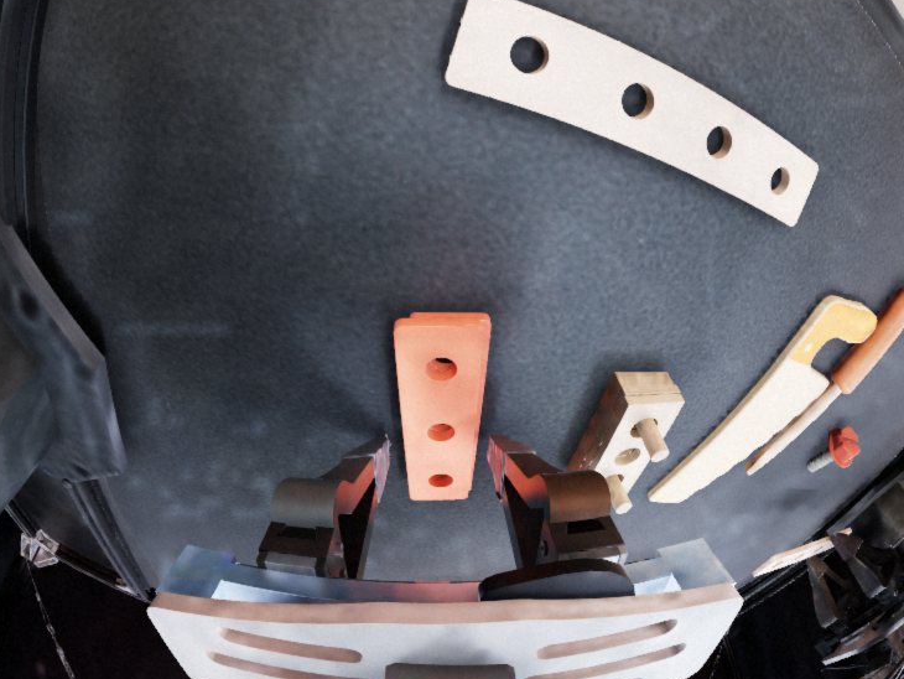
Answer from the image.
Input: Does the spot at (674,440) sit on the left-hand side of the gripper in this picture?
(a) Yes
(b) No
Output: (b)
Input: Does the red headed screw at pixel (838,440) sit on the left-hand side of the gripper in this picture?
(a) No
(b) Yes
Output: (a)
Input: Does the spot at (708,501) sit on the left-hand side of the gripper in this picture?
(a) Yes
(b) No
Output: (b)
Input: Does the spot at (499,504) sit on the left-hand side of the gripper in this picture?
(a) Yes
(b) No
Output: (b)
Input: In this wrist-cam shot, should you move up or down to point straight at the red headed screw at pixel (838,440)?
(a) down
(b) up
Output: (a)
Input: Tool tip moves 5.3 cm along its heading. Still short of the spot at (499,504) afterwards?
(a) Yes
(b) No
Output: (b)
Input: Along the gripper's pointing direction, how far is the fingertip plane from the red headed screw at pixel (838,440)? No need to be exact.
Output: 1 cm
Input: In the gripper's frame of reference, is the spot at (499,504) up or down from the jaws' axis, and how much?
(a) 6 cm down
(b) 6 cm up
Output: (a)
